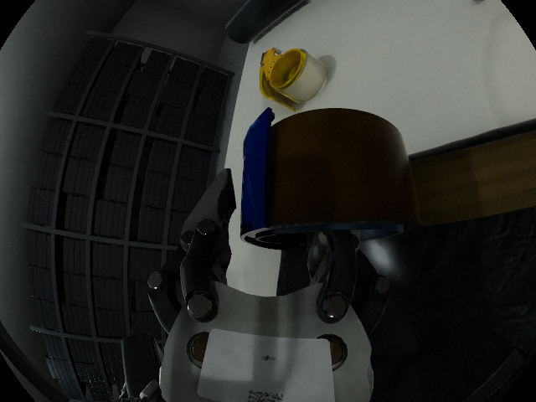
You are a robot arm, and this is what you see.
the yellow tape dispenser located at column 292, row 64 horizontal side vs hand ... right
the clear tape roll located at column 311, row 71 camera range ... 26.1 cm
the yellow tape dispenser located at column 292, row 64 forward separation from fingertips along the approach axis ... 28.0 cm
